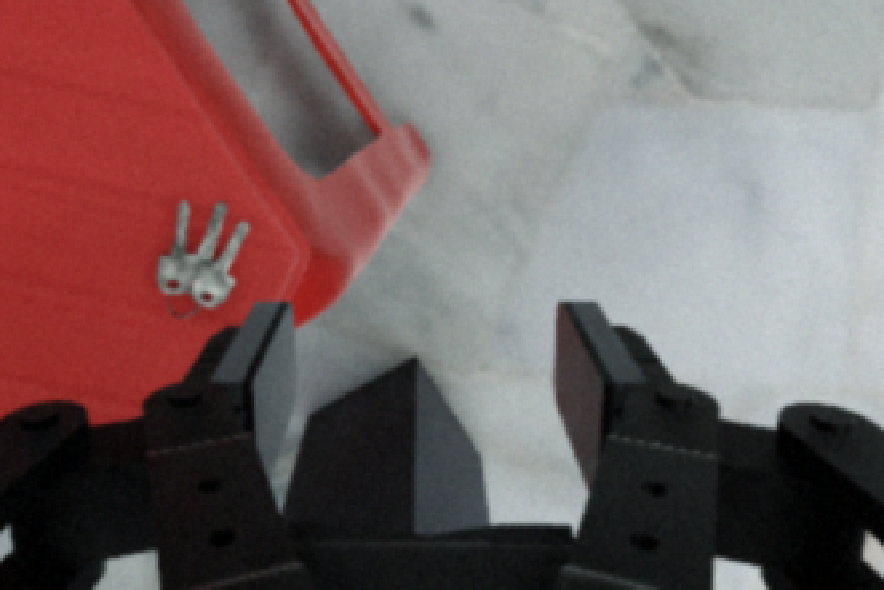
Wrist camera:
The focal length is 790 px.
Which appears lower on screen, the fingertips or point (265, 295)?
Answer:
The fingertips
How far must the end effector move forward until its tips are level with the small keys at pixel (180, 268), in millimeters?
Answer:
211
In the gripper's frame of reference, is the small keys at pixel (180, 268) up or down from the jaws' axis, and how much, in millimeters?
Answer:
down 56
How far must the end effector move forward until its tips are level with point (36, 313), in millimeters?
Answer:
215
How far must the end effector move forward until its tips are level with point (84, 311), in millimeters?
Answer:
215
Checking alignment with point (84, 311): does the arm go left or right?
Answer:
left
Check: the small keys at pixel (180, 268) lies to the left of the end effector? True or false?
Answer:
True
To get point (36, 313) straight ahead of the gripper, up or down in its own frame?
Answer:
down
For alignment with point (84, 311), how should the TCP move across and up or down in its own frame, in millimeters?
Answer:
left 163, down 79
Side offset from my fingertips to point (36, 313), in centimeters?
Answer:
left 18.7
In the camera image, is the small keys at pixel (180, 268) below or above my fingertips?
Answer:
Above
